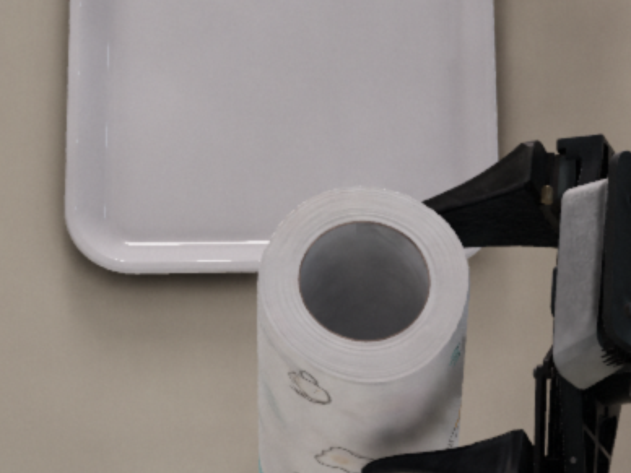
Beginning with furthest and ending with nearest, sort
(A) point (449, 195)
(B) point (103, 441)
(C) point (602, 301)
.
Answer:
(B) point (103, 441)
(A) point (449, 195)
(C) point (602, 301)

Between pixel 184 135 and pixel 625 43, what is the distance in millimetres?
208

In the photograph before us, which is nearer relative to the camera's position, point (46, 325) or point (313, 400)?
point (313, 400)

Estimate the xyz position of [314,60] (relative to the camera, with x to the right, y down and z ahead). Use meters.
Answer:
(0.000, -0.081, 1.866)

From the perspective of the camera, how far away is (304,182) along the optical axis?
1.838m

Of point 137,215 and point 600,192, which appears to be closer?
point 600,192

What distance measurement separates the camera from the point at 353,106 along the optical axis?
6.085 feet

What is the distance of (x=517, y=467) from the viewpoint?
4.997 ft

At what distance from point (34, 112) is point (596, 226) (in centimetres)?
43.9

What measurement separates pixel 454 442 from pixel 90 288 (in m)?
0.235

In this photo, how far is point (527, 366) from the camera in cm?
179.8

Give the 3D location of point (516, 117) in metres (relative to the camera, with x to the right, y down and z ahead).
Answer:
(0.092, -0.054, 1.853)

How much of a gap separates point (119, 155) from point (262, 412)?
0.253m

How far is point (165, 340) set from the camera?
1.808 m

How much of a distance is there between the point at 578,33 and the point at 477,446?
378 millimetres

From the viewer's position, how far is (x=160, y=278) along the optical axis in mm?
1821

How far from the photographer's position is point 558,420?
5.099ft

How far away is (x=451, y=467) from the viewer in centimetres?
154.6

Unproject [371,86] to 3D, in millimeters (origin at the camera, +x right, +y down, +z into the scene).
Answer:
(26, -69, 1859)

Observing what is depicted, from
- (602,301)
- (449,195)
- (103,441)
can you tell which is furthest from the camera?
(103,441)

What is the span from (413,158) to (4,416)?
22.2 centimetres

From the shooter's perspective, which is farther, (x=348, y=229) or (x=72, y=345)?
(x=72, y=345)

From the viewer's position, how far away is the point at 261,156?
1.844 metres
